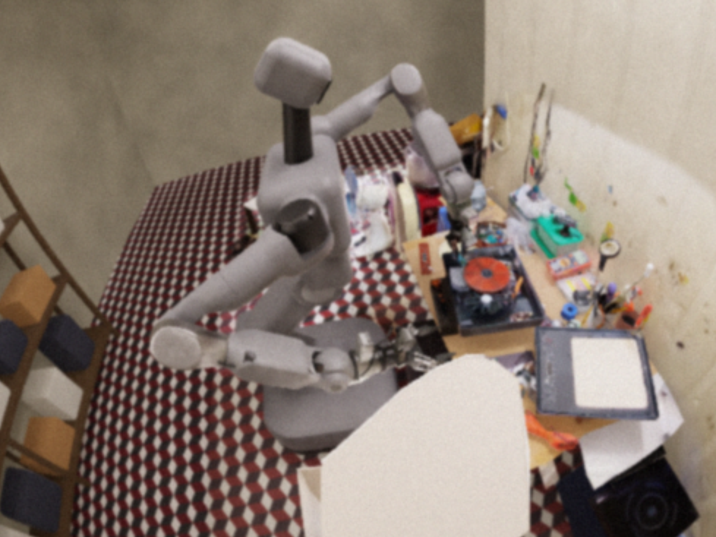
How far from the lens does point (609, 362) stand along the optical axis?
0.875 metres

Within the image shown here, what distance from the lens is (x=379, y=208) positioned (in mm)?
2173

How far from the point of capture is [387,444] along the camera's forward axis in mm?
550

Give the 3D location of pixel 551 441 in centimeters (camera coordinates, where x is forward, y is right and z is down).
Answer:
(82.2, 50.9, 46.9)

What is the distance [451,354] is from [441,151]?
1.844 feet

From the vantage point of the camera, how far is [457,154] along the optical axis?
3.296ft

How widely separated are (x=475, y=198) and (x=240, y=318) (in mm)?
1257

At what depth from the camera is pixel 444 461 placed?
51.1 cm

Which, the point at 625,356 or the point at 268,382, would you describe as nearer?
the point at 268,382

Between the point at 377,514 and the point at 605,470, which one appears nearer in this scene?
the point at 377,514

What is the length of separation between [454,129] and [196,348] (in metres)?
2.072

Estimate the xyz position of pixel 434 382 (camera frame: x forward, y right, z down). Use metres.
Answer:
(0.616, 0.131, 0.200)

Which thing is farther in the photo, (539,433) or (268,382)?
(539,433)

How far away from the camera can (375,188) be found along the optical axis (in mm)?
2045

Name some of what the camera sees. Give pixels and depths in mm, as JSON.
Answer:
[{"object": "black cooktop", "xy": [658, 518], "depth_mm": 649}, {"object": "large white slab", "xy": [406, 490], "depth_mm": 489}, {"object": "appliance top panel", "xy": [623, 369], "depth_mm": 846}]

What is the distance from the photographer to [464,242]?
1118 mm

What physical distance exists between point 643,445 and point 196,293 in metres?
1.265

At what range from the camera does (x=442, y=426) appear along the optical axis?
0.554 m
